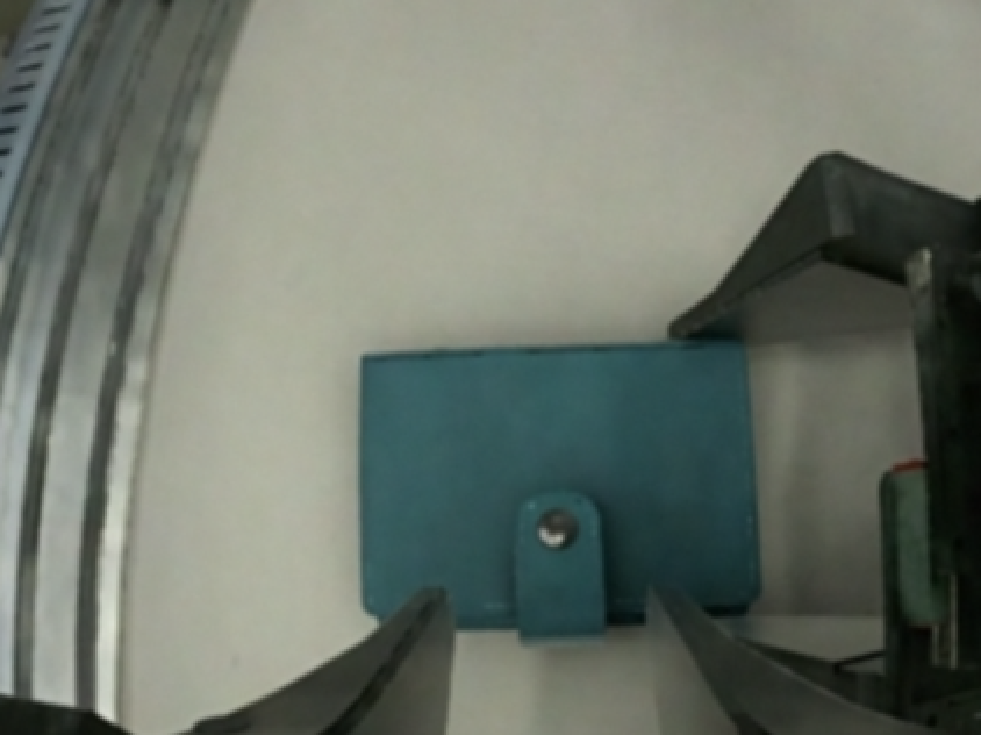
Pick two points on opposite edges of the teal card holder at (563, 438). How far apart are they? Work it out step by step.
Actual size ≈ 10.6 cm
Opposite edges: (358, 501), (757, 489)
Size in the image = sqrt((757 - 358)^2 + (501 - 489)^2) = 399 px
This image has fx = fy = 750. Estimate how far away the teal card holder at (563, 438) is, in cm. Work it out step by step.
Distance from the camera = focal length * actual size / size in the image = 750 * 10.6 / 399 = 19.9 cm
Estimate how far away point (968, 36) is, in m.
0.245
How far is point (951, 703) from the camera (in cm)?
13.3
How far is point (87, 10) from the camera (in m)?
0.243
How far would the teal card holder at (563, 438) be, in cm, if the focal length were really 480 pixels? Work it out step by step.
Distance from the camera = focal length * actual size / size in the image = 480 * 10.6 / 399 = 12.8 cm
